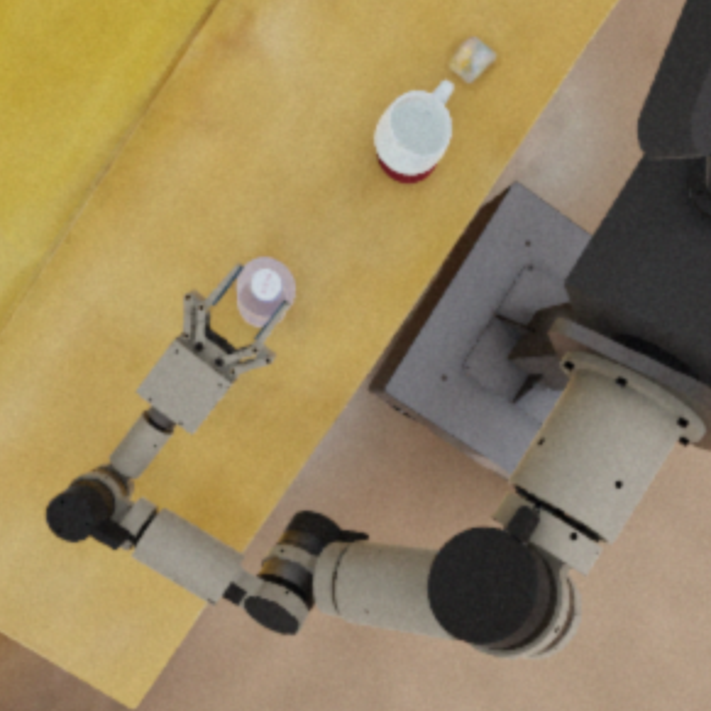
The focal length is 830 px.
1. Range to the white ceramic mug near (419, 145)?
approx. 1.21 m
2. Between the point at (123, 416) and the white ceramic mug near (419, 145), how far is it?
approx. 0.56 m
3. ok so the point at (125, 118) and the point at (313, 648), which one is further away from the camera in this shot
the point at (313, 648)
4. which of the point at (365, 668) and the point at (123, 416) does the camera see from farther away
the point at (365, 668)
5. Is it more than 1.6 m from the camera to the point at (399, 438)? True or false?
true
